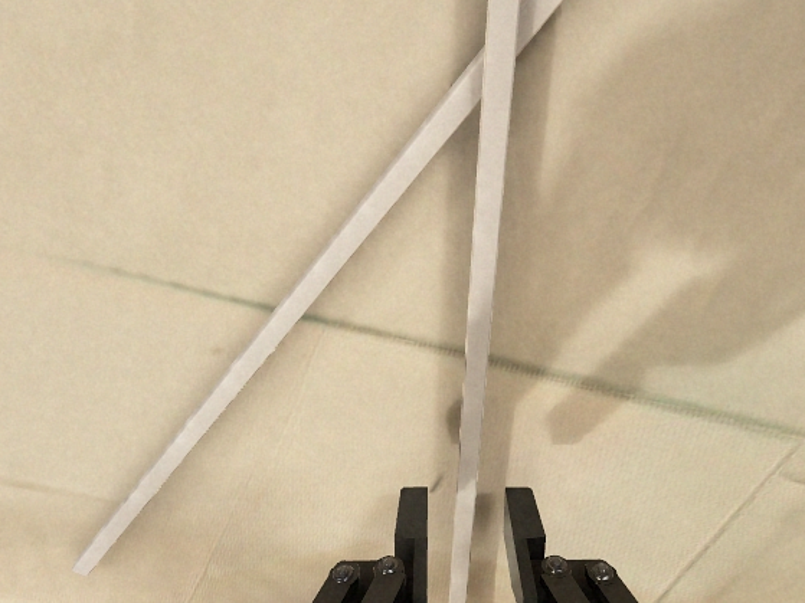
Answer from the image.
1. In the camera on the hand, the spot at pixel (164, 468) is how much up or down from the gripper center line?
up: 9 millimetres
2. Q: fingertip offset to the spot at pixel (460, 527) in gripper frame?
left: 1 millimetre, then down: 9 millimetres, then forward: 5 millimetres
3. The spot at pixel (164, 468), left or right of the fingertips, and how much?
left: 84 millimetres
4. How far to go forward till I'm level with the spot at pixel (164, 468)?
8 millimetres
